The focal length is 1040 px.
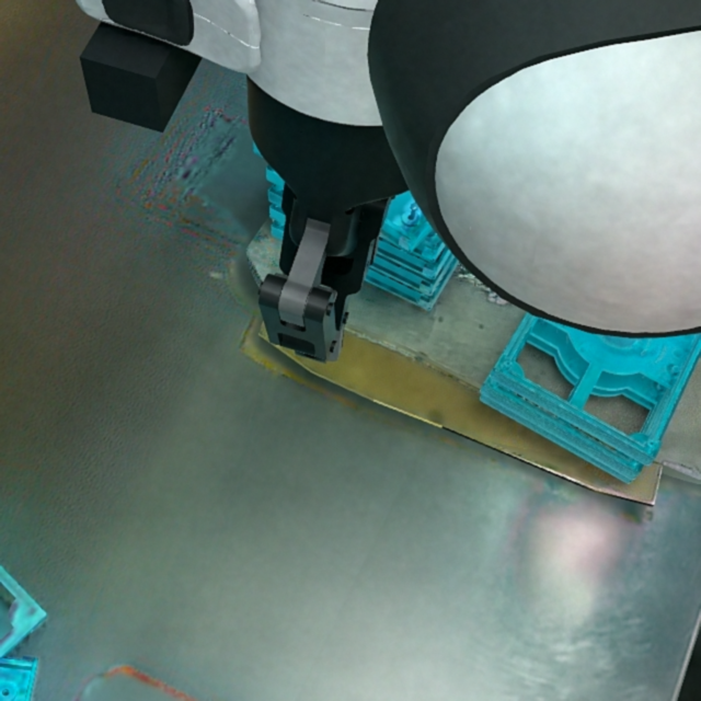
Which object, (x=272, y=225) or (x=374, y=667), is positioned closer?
(x=374, y=667)

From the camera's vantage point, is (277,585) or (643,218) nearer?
(643,218)

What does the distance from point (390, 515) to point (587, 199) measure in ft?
1.49

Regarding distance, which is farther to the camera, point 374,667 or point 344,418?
point 344,418

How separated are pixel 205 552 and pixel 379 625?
0.346 ft

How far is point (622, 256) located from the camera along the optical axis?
0.572 feet

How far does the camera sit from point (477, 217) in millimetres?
183

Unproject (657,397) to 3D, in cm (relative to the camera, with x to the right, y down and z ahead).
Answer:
(17.8, 2.7, 60.5)

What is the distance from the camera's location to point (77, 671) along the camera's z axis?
1.808 feet

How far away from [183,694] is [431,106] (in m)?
0.45

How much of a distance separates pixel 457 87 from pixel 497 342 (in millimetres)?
473

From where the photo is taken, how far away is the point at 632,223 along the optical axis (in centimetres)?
16.8

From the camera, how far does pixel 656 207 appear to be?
16.4 cm

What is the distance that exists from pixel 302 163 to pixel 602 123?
0.20 m

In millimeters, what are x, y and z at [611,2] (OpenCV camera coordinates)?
(38, -50, 151)

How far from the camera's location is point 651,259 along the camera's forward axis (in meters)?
0.17

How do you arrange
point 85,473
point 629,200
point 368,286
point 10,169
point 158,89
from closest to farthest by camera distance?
point 629,200 → point 158,89 → point 85,473 → point 368,286 → point 10,169

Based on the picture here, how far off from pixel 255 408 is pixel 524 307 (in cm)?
43.9

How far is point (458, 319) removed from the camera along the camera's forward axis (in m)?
0.64

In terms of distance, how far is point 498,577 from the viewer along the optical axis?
23.30 inches

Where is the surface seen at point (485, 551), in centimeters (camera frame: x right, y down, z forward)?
(7.8, 11.5, 59.9)

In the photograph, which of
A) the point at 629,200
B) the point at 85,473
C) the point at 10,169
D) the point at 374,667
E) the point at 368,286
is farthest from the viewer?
the point at 10,169

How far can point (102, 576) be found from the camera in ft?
1.89
